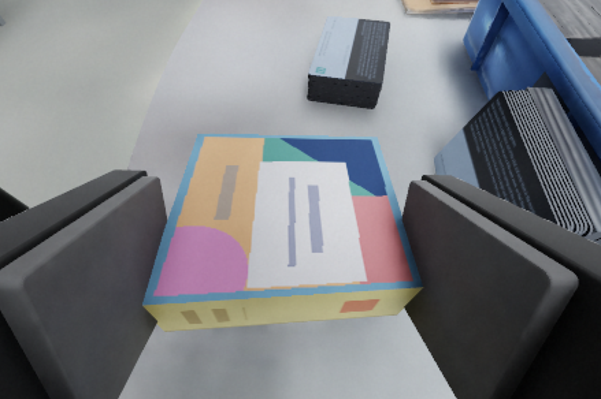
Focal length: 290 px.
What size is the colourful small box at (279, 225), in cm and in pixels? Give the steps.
Physical span ~ 5.3 cm
Edges: (163, 234), (402, 217)
Apparent span = sqrt((402 - 163)**2 + (234 - 217)**2) = 240 px
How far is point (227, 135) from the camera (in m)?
0.081
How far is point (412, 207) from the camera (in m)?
0.060
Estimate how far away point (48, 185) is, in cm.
118.1
